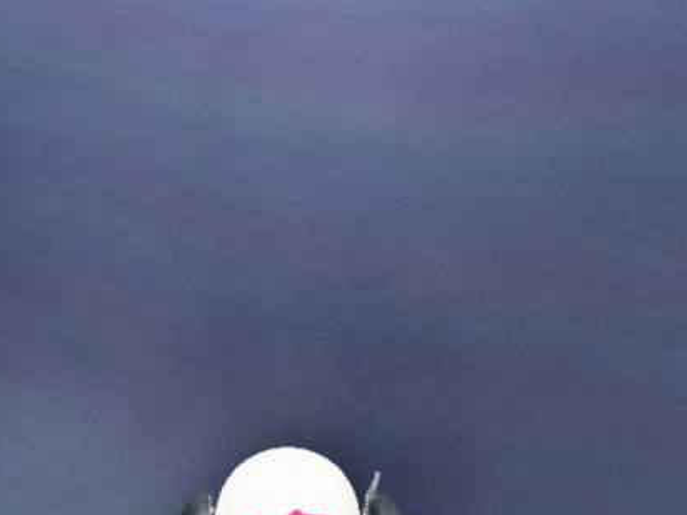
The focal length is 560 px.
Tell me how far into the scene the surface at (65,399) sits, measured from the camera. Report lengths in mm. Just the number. 130
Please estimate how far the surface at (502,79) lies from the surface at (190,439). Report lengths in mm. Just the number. 112
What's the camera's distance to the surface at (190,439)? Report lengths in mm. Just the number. 132
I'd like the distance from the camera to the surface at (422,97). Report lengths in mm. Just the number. 132
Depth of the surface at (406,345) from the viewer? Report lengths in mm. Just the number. 135
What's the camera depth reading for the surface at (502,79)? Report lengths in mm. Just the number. 133
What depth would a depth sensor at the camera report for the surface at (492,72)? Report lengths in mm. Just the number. 133
